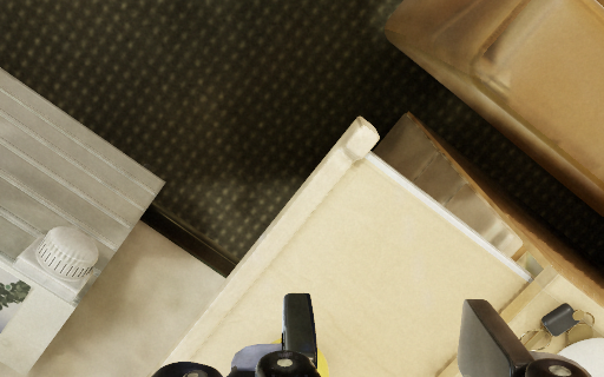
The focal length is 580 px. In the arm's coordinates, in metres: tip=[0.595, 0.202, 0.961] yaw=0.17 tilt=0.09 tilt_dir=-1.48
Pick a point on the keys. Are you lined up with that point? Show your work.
Keys: at (558, 321)
Spot straight below the gripper: (313, 42)
Gap right in the image ~ 0.204 m
Gap up in the image ~ -0.167 m
Image right, in the arm's axes = (cos(yaw), sin(yaw)) = (cos(0.17), sin(0.17)) = (0.986, 0.169)
Image up, in the arm's axes = (-sin(yaw), cos(yaw)) = (-0.169, 0.986)
Move = gap right * image right + gap up * image up = 0.204 * (0.986, 0.169) + (-0.167) * (-0.169, 0.986) = (0.229, -0.130) m
New position = tip + move = (0.595, 0.202) + (0.229, -0.130) = (0.824, 0.072) m
Distance to move = sqrt(0.229**2 + (-0.130)**2) = 0.263 m
Lined up (within 0.02 m)? 0.263 >= 0.02, so no
